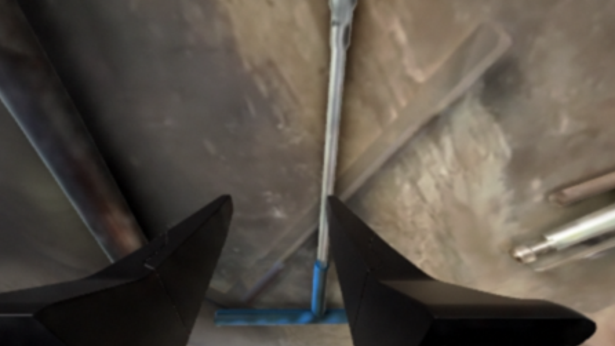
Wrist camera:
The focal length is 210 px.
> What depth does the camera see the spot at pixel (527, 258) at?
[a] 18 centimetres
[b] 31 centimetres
[a] 18 centimetres
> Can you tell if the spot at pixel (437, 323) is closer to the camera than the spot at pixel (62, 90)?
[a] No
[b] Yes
[b] Yes
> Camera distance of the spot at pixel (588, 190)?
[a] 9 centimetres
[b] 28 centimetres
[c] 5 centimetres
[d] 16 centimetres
[d] 16 centimetres
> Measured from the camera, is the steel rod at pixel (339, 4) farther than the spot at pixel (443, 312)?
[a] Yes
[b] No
[a] Yes
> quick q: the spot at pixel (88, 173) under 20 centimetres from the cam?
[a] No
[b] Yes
[b] Yes
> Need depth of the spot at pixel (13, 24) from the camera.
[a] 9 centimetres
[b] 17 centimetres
[a] 9 centimetres
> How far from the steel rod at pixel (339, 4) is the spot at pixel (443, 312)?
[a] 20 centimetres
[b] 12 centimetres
[b] 12 centimetres
